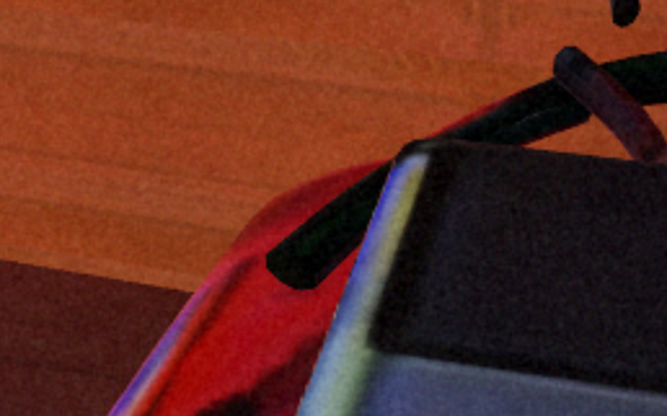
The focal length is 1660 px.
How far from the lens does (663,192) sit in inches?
8.61

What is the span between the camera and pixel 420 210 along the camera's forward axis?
0.212 m

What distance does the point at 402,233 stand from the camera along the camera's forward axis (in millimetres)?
206

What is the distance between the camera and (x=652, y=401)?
17.6 cm

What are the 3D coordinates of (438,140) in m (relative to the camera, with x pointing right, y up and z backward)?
(0.014, 0.009, -0.231)

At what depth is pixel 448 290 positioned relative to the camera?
194 millimetres

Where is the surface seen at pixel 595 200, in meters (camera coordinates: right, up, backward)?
(0.033, 0.001, -0.216)

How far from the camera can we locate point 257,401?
0.260 meters

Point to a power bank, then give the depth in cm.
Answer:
(595,409), 17.4 cm

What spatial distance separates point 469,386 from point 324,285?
0.382 feet

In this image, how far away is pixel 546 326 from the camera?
18.8 centimetres

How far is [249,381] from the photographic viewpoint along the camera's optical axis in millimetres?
265
